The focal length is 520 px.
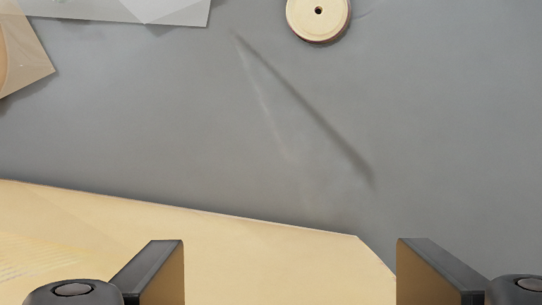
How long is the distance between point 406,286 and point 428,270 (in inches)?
0.59

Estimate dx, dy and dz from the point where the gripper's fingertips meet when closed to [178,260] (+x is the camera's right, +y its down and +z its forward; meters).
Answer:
(-0.023, -0.006, -0.009)

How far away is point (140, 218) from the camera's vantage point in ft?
1.006

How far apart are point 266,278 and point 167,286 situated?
0.487 feet

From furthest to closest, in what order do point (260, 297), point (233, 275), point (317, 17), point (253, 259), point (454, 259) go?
point (317, 17), point (253, 259), point (233, 275), point (260, 297), point (454, 259)

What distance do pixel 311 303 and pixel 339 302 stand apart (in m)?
0.012

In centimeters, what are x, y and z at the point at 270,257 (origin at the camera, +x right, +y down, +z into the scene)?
(0.0, 5.5, 27.0)

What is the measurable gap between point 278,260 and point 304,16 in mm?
156

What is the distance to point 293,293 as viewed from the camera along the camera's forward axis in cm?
22.3

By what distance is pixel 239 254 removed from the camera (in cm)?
27.0

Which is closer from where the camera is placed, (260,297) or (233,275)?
(260,297)

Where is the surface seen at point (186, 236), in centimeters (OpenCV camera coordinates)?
(-4.7, 4.7, 28.8)

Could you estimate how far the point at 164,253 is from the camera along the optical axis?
99 millimetres

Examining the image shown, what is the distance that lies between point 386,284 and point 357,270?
0.020 m

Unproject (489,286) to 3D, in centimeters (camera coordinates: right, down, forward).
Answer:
(2.9, 1.8, 6.8)

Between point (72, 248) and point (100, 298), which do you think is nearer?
point (100, 298)

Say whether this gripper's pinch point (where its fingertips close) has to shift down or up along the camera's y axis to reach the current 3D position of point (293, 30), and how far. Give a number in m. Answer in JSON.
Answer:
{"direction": "up", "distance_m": 0.106}

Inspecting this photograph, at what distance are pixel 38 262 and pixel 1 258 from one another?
0.047ft

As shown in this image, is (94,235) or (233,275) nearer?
(233,275)

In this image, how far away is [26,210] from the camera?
0.931 ft

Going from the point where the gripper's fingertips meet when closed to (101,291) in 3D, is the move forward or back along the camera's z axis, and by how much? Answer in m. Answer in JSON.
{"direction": "back", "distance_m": 0.049}

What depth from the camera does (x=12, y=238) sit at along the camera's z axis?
9.49 inches

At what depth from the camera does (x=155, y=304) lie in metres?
0.085

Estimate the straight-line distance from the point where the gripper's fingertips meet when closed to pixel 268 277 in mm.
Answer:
129

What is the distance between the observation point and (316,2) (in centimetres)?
32.8

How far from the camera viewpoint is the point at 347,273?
253mm

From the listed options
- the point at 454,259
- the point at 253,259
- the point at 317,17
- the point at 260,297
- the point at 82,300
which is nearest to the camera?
the point at 82,300
